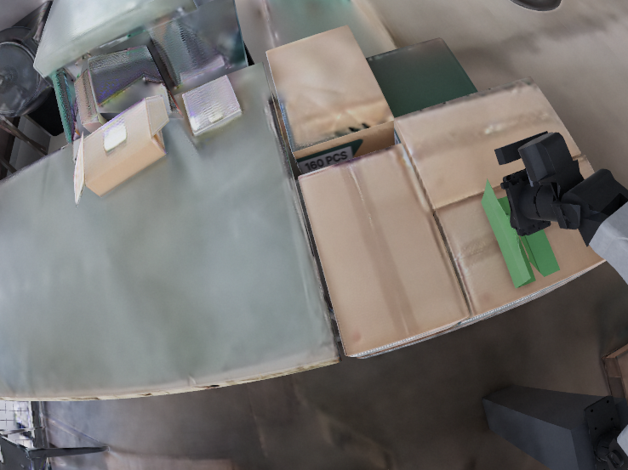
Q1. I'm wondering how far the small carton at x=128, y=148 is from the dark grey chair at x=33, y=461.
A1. 1444 millimetres

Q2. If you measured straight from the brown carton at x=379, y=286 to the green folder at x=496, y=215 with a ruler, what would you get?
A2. 287 millimetres

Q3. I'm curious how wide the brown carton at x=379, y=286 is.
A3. 275 millimetres

